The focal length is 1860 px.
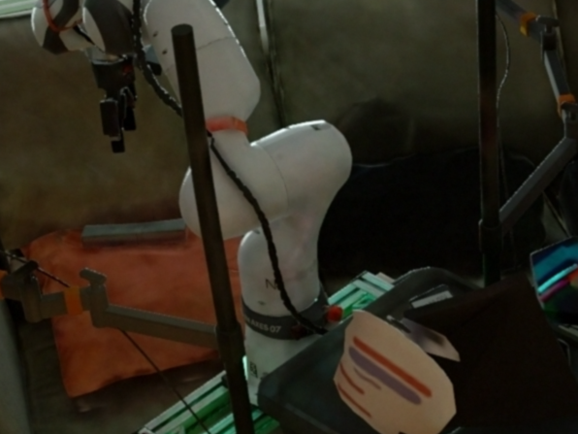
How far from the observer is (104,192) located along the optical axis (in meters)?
3.486

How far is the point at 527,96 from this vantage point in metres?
3.548

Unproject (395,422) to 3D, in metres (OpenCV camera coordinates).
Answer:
(0.123, 0.239, 2.164)

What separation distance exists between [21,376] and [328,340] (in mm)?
944

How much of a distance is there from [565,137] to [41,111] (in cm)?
112.0

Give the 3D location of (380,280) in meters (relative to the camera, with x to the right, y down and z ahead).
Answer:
(0.144, 0.099, 2.920)

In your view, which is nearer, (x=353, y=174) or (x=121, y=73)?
(x=121, y=73)

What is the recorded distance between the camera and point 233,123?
2.497 m

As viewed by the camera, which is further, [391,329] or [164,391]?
[164,391]

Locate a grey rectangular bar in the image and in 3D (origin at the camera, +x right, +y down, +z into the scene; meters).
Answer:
(136, 232), at (-0.275, 0.028, 3.359)

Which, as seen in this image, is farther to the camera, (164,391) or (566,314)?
(164,391)

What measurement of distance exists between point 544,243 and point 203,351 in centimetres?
70.1

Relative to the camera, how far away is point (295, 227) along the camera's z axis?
8.436 feet

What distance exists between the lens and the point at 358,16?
137.40 inches

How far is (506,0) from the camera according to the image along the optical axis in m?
3.004

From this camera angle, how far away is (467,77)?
3519 millimetres

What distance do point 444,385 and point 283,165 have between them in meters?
0.540

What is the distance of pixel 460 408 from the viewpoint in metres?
2.316
